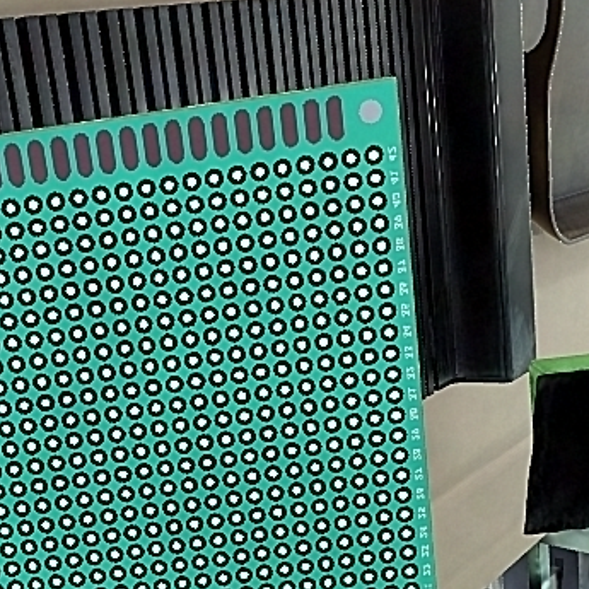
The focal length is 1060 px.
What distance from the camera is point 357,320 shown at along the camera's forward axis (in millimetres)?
124

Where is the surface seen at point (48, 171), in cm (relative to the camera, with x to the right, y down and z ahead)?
(-2.7, -1.4, 11.5)

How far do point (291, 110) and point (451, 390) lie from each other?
455 millimetres

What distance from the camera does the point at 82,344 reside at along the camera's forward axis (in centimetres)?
12.0

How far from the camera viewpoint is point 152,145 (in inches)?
4.59

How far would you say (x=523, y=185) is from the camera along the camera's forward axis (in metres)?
0.494

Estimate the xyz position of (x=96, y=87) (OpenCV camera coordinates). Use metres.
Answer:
(-0.061, -0.063, 0.323)

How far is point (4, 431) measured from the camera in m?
0.120

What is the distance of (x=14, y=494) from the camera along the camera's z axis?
122 millimetres

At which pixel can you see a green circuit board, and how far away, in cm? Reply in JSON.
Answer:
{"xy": [43, 543], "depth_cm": 12.4}

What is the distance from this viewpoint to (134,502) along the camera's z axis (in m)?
0.124

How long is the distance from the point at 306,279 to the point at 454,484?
46.6 cm

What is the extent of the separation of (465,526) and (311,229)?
0.486 m

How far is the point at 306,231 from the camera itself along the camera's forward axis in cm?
12.1
